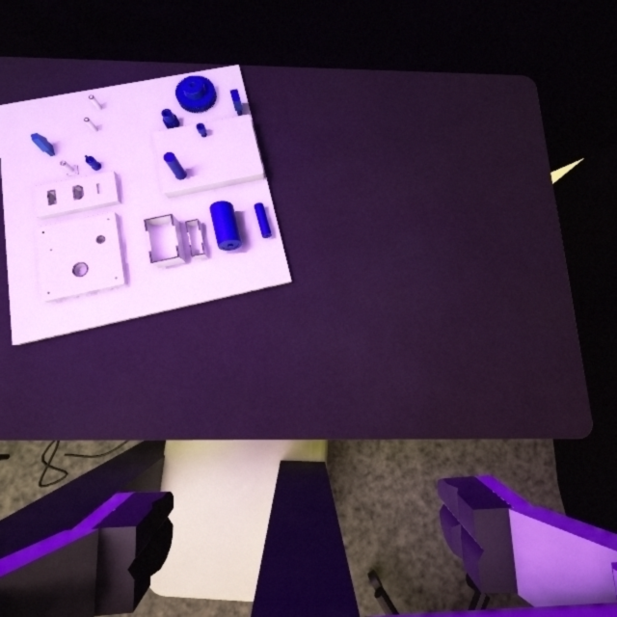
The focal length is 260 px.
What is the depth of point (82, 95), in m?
0.421
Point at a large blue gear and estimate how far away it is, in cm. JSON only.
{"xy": [202, 90], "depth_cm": 40.9}
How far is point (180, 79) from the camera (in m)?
0.432
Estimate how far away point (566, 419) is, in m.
0.364
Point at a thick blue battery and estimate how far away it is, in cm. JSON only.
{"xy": [227, 231], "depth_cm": 35.4}
